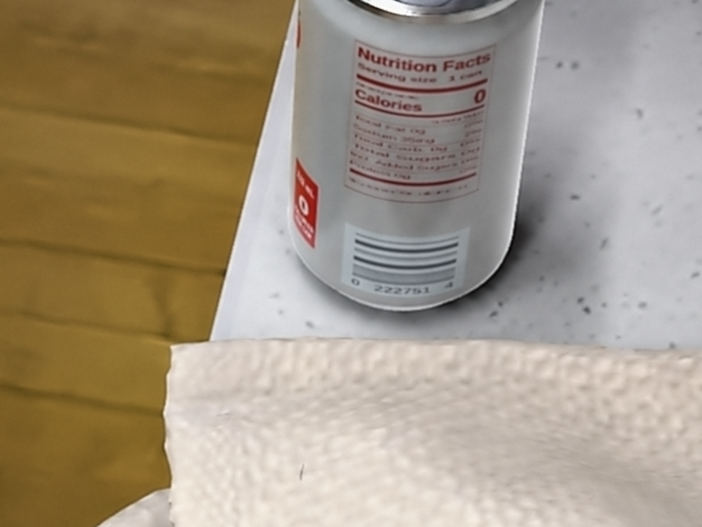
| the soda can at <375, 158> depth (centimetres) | 70.5 |
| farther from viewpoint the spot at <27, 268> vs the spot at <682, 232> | spot at <27, 268> |
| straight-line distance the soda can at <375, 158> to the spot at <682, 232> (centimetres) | 10.8 |
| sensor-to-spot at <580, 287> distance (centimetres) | 76.2 |
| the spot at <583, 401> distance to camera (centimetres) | 70.1 |
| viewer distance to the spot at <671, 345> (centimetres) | 75.0 |
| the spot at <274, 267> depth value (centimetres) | 76.1 |
